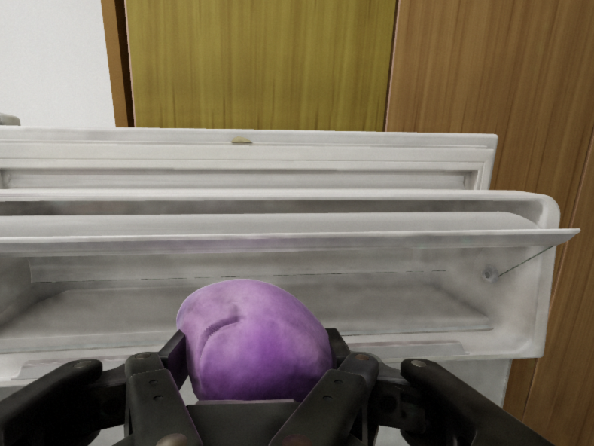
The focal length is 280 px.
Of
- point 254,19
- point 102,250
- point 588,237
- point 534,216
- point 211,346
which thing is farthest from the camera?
point 588,237

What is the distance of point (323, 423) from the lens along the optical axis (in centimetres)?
6.0

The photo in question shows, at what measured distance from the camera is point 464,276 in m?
0.28

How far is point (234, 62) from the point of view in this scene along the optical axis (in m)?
0.39

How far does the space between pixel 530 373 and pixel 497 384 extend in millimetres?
402

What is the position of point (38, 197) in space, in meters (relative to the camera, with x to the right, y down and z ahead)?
(-0.157, -0.014, 0.156)

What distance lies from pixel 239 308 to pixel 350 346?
11.1cm

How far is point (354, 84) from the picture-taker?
41.3 centimetres

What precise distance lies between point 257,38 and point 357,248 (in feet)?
1.12

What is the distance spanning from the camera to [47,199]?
0.16 meters

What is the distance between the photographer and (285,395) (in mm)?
105

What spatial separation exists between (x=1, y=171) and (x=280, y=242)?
0.27m

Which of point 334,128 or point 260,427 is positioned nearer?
point 260,427

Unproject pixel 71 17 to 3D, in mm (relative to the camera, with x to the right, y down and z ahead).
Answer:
(-718, -640, 860)

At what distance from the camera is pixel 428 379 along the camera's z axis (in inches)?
3.57

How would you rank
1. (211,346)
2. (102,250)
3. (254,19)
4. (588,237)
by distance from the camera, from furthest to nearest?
(588,237), (254,19), (102,250), (211,346)

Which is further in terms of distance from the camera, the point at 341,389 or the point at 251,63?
the point at 251,63

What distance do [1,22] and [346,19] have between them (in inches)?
44.78

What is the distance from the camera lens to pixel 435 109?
17.18 inches

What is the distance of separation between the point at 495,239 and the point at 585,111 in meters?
0.45

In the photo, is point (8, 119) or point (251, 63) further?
point (251, 63)

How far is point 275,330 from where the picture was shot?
0.11 meters

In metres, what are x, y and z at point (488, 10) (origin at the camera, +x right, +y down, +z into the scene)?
(0.254, -0.284, 0.423)
